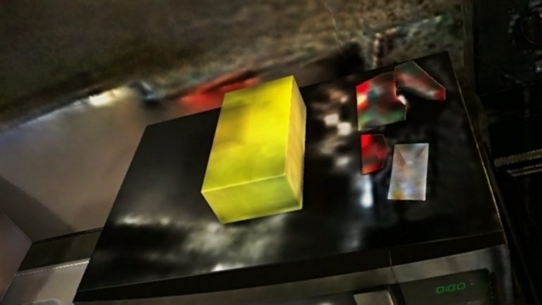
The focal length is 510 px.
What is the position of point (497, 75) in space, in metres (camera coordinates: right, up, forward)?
(0.294, 0.100, 0.659)

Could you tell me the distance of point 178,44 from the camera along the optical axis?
2.567 feet

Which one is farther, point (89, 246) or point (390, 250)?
point (89, 246)

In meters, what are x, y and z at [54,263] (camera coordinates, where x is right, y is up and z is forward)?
(-0.456, -0.234, 1.067)

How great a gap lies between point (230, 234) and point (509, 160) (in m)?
0.461

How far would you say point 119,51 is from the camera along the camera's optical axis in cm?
79.9

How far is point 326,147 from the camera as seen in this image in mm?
582

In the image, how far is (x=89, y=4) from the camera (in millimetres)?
747

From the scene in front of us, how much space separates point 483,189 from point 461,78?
1.243 ft

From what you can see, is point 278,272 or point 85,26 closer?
point 278,272

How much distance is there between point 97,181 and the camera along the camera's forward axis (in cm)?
100.4

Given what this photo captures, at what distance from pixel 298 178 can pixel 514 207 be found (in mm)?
352

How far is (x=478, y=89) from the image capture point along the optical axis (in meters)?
0.673

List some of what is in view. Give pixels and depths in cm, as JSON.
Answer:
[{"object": "red packet", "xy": [375, 144], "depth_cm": 55.0}, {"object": "yellow box", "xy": [261, 147], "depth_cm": 53.3}, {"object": "multicoloured packet", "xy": [372, 101], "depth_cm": 60.6}, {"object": "white packet", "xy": [408, 159], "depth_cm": 51.9}]

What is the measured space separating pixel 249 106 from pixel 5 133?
57.3cm

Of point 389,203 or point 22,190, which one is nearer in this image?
point 389,203

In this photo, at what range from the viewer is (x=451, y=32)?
742 millimetres

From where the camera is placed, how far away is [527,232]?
66.5 cm
